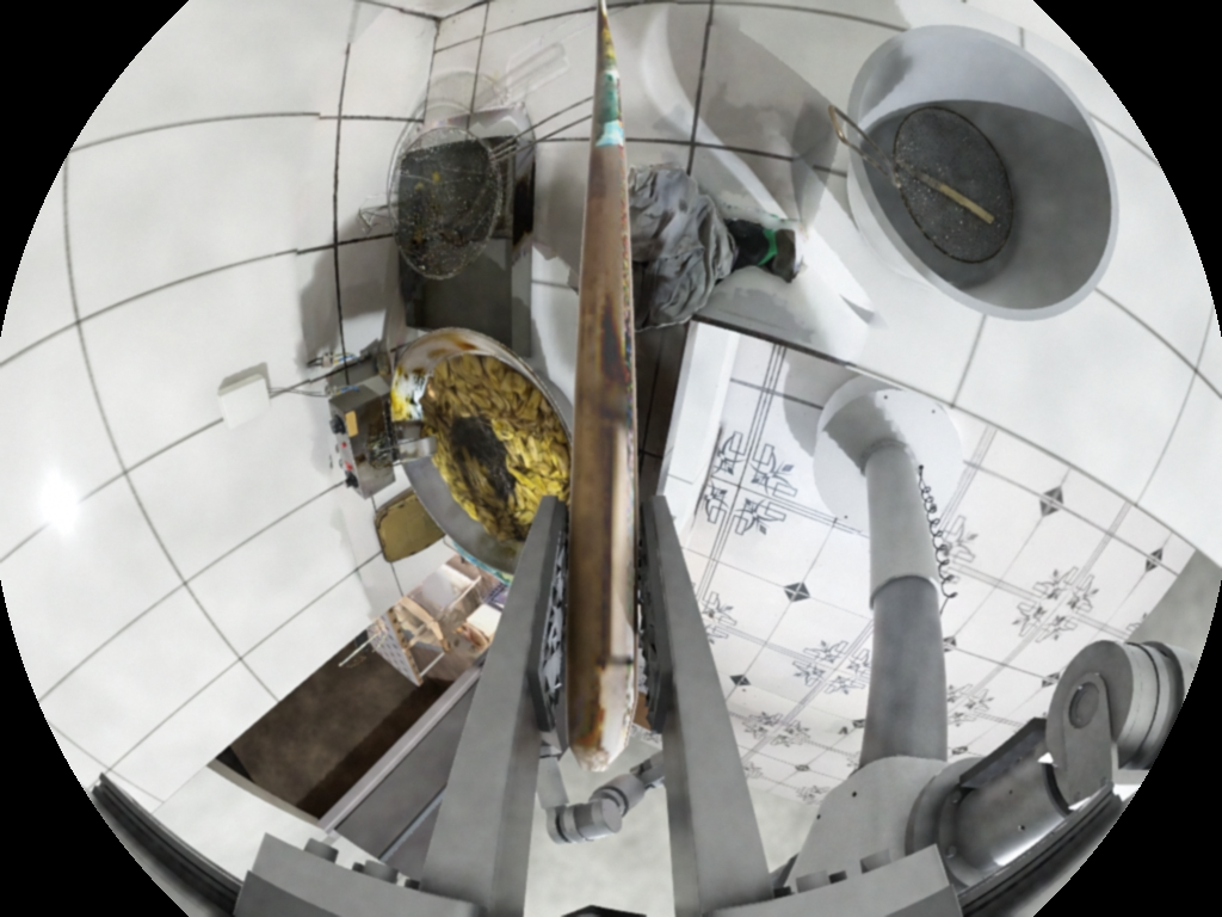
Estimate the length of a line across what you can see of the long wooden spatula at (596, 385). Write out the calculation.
Actual size: about 1.6 cm
Opposite edges: (574, 385), (636, 385)
Size in pixels = 636 - 574 = 62 px
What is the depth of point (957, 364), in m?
0.54
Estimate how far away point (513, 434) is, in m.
0.85
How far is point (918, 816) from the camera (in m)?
0.22
